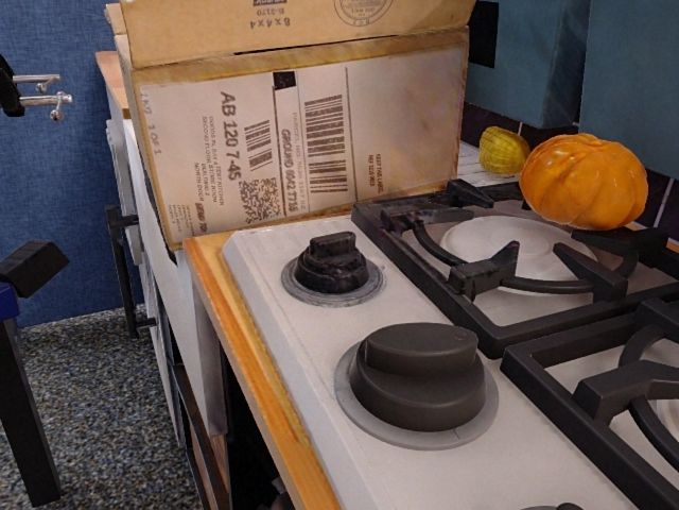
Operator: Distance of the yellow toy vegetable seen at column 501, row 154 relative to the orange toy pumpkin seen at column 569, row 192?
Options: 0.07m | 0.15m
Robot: 0.15m
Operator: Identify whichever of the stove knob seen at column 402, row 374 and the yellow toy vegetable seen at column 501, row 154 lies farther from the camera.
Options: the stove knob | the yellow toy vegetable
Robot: the yellow toy vegetable
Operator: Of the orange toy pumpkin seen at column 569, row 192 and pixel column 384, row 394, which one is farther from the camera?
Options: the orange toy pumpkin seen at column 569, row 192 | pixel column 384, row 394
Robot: the orange toy pumpkin seen at column 569, row 192
